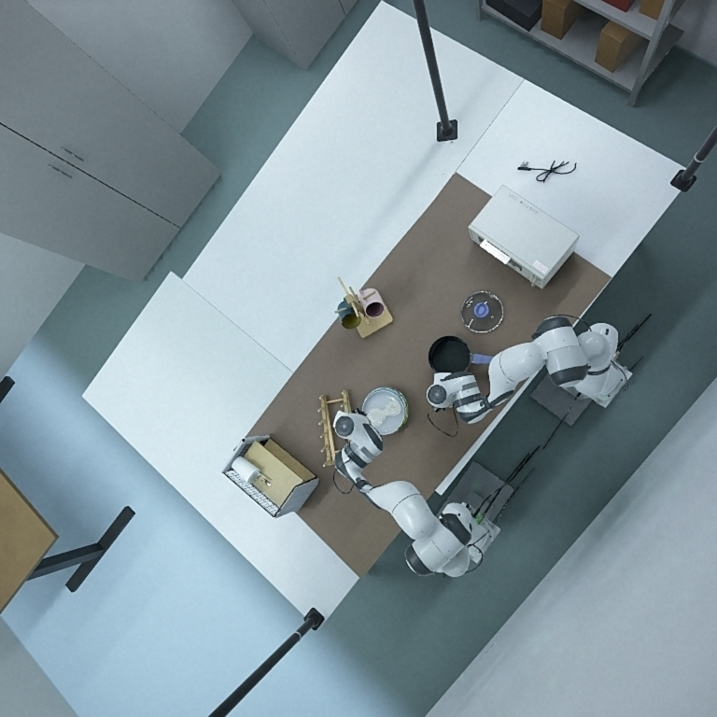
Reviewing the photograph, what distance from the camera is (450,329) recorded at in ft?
7.69

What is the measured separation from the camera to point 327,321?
8.178ft

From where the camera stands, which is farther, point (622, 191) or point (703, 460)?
point (622, 191)

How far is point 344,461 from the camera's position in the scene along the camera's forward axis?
187.3 centimetres

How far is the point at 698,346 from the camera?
9.094ft

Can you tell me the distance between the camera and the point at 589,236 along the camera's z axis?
2239 mm

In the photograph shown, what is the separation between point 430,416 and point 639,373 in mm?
1236

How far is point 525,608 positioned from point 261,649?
1.50 meters

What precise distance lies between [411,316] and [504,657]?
5.041 ft

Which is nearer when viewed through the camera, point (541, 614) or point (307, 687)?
point (541, 614)

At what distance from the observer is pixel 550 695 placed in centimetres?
173.9

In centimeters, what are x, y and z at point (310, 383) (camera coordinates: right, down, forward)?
(-21.2, 10.9, 248.1)

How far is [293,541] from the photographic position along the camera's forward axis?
2.43 metres

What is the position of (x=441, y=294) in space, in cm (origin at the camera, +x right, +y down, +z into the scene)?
(34.9, -27.0, 237.0)

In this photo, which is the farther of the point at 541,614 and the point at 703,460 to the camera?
the point at 541,614

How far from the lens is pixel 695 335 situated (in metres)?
2.78

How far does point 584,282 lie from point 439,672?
2.12 metres

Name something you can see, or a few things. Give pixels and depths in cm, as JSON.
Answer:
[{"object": "wooden plate rack", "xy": [327, 432], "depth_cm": 236.7}, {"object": "pink mug", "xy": [374, 306], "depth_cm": 231.7}, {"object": "white toaster oven", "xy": [498, 227], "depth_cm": 214.1}, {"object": "glass pot lid", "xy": [484, 311], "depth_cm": 227.8}, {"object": "tan box", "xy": [298, 477], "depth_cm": 229.0}]
